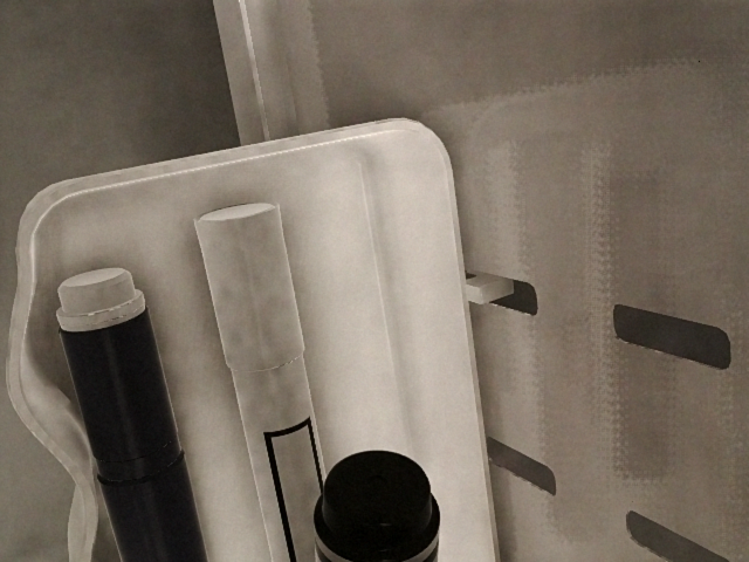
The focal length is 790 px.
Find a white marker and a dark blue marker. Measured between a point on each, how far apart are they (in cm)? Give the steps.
White marker: pixel (279, 434), depth ≈ 16.6 cm
Dark blue marker: pixel (141, 412), depth ≈ 15.1 cm
Difference across the image ≈ 2.6 cm
Depth difference = 16.6 - 15.1 = 1.5 cm
Straight-line distance = √(difference across the image² + depth difference²) = √(2.6² + 1.5²) = 3.0 cm
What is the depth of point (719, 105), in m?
0.107
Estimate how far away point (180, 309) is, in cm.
16.8
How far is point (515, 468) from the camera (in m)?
0.643
